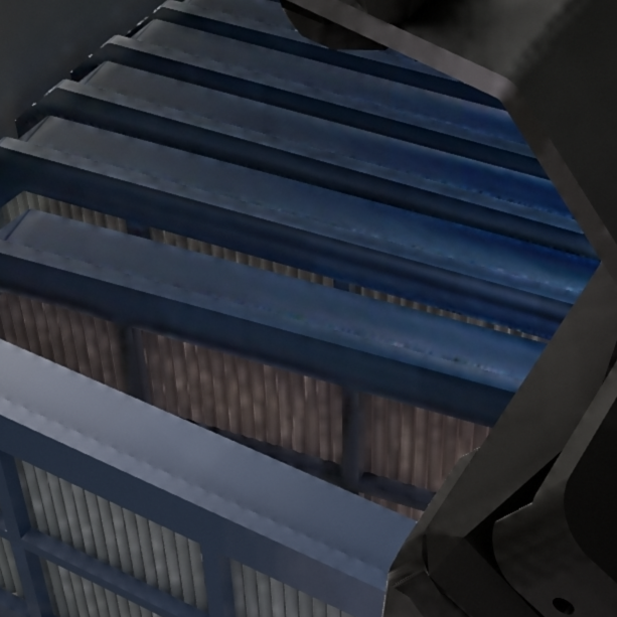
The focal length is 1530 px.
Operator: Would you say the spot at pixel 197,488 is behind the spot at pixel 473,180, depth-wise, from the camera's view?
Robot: no
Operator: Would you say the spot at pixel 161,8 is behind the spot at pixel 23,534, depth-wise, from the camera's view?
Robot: yes
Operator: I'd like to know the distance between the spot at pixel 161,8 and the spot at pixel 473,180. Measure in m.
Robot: around 0.099 metres
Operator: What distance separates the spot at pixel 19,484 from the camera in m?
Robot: around 0.314 metres
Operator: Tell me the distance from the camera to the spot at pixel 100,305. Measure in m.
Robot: around 0.324 metres
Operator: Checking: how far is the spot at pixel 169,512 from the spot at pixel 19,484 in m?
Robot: around 0.046 metres
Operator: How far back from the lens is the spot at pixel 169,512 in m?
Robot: around 0.283 metres
